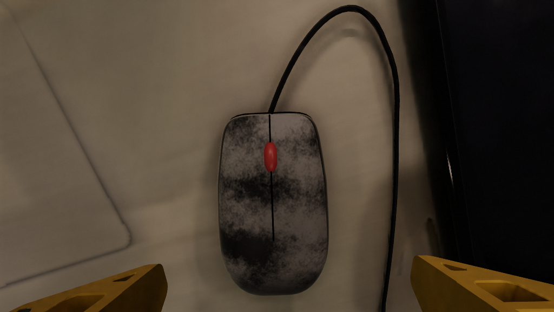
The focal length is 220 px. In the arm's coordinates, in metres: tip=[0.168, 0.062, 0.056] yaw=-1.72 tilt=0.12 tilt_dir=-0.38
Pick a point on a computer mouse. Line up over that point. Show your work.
Computer mouse: pixel (270, 185)
Where the gripper would land: (284, 242)
Gap right in the picture: about -0.005 m
Gap up in the picture: about 0.027 m
Picture right, in the arm's axes = (cos(yaw), sin(yaw)) = (cos(-1.72), sin(-1.72)) = (-0.149, -0.989)
Picture up, in the arm's axes = (-sin(yaw), cos(yaw)) = (0.989, -0.149)
Move = gap right * picture right + gap up * picture up = -0.005 * (-0.149, -0.989) + 0.027 * (0.989, -0.149) = (0.027, 0.001) m
Target = tip + move = (0.168, 0.062) + (0.027, 0.001) = (0.195, 0.063) m
Distance to move = sqrt(0.027^2 + 0.001^2) = 0.027 m
Lined up before moving (within 0.02 m)? 0.027 >= 0.02, so no
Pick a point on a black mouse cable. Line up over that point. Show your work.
Black mouse cable: pixel (318, 25)
Where the gripper would land: (284, 242)
Gap right in the picture: about 0.023 m
Gap up in the picture: about 0.098 m
Picture right, in the arm's axes = (cos(yaw), sin(yaw)) = (cos(-1.72), sin(-1.72)) = (-0.149, -0.989)
Picture up, in the arm's axes = (-sin(yaw), cos(yaw)) = (0.989, -0.149)
Move = gap right * picture right + gap up * picture up = 0.023 * (-0.149, -0.989) + 0.098 * (0.989, -0.149) = (0.093, -0.037) m
Target = tip + move = (0.168, 0.062) + (0.093, -0.037) = (0.261, 0.025) m
Distance to move = sqrt(0.093^2 + (-0.037)^2) = 0.100 m
Lined up before moving (within 0.02 m)? 0.100 >= 0.02, so no
